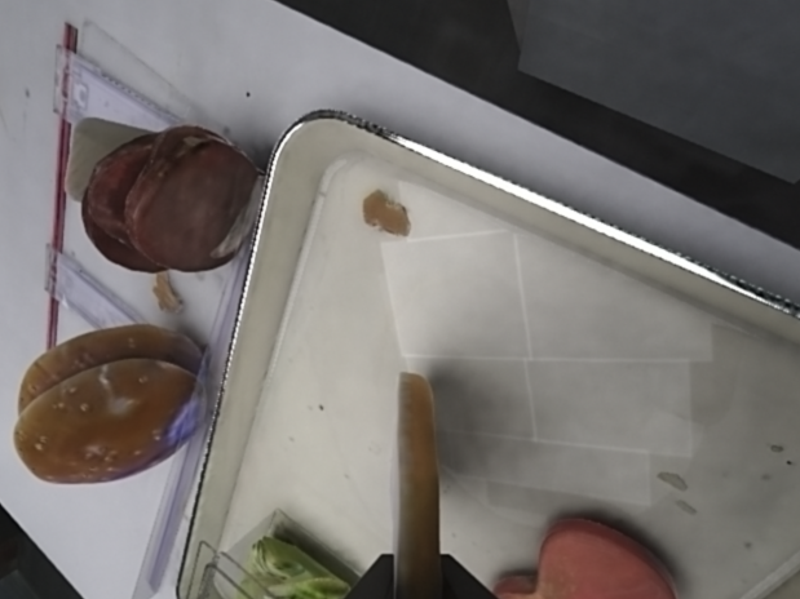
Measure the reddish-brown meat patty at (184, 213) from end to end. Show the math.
Actual size ≈ 6.2 cm
Edge pixels: (167, 268), (210, 134)
Apparent size = √((210 - 167)² + (268 - 134)²) = 141 px
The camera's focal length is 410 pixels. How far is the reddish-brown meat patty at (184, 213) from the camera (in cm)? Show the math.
Depth = focal length × actual size / apparent size = 410 × 6.2 / 141 = 18.0 cm
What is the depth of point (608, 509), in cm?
17.0
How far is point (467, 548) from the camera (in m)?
0.206
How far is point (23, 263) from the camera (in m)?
0.329
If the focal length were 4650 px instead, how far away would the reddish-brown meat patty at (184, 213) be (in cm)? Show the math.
Depth = focal length × actual size / apparent size = 4650 × 6.2 / 141 = 204.5 cm
